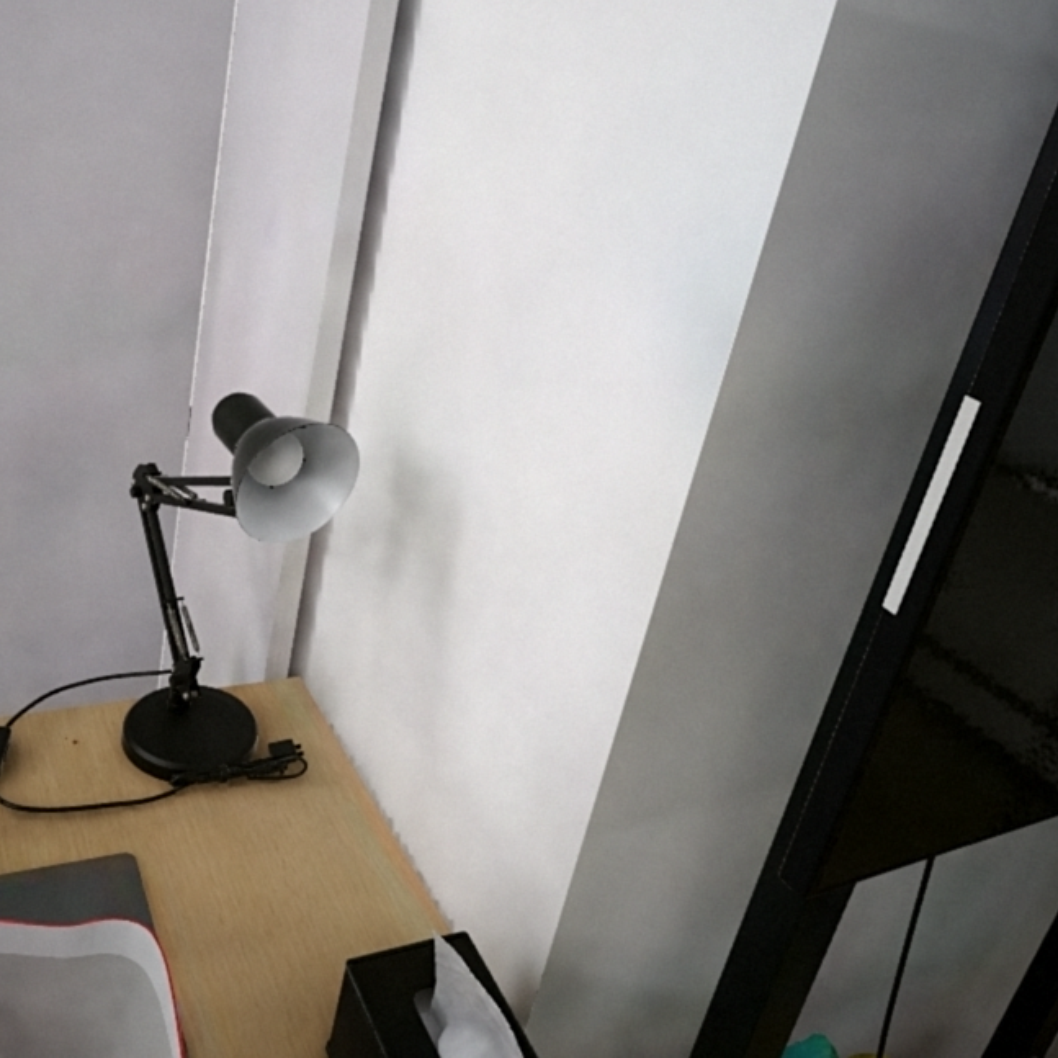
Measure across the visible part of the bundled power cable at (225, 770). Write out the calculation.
Actual size ≈ 13.6 cm
Opposite edges: (168, 782), (300, 756)
Size in the image = √((300 - 168)² + (782 - 756)²) = 135 px
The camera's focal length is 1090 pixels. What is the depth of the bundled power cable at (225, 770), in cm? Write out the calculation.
Distance from the camera = focal length × actual size / size in the image = 1090 × 13.6 / 135 = 109.8 cm
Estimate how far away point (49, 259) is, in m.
1.373
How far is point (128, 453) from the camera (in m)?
1.550
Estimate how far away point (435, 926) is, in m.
1.021
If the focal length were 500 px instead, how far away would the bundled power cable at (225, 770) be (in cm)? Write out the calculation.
Distance from the camera = focal length × actual size / size in the image = 500 × 13.6 / 135 = 50.4 cm
